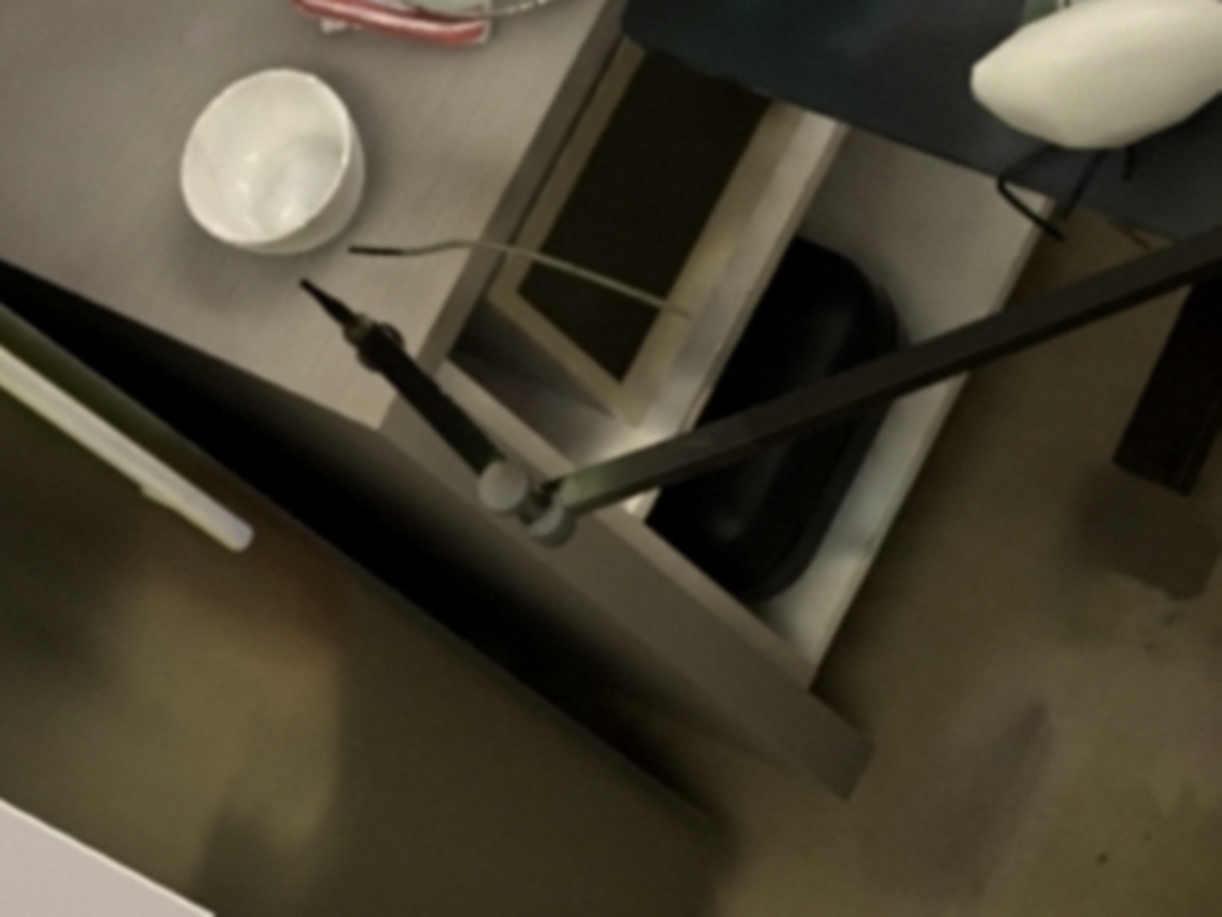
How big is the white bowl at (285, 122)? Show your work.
Physical size ≈ 13.4 cm
Edge pixels: (272, 69), (272, 253)
Size in pixels = 253 - 69 = 184 px
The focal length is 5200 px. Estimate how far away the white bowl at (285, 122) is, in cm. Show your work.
Depth = focal length × physical size / size in pixels = 5200 × 13.4 / 184 = 378.7 cm
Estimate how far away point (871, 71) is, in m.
3.466
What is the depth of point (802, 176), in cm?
398.6
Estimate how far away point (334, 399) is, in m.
3.605
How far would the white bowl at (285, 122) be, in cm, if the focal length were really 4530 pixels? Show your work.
Depth = focal length × physical size / size in pixels = 4530 × 13.4 / 184 = 329.9 cm
